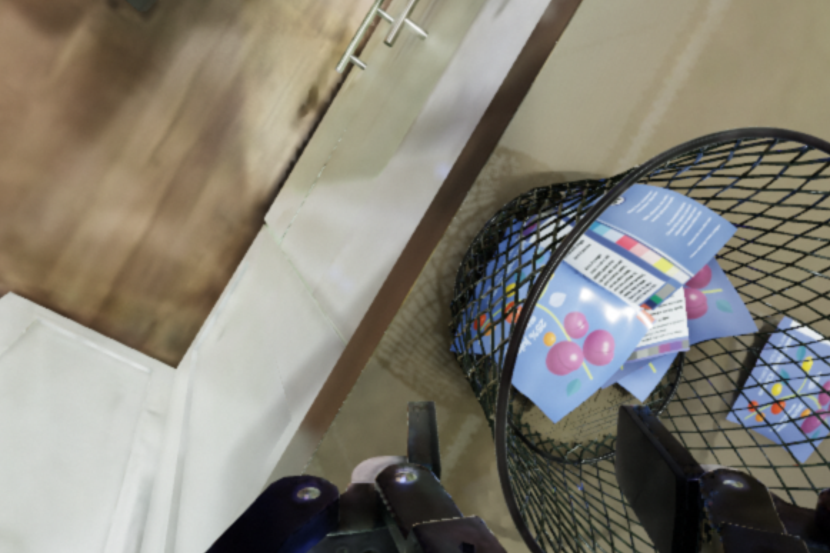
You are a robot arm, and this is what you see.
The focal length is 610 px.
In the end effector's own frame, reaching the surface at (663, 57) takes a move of 0.09 m right, 0.12 m up and 0.16 m forward.
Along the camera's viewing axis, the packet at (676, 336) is 0.29 m out.
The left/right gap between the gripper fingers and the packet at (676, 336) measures 0.09 m right.
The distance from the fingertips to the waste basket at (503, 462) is 0.02 m.
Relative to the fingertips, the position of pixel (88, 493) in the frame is lower.
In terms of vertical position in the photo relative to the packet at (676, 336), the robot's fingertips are further down.
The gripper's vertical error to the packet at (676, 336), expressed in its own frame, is 0.01 m down.
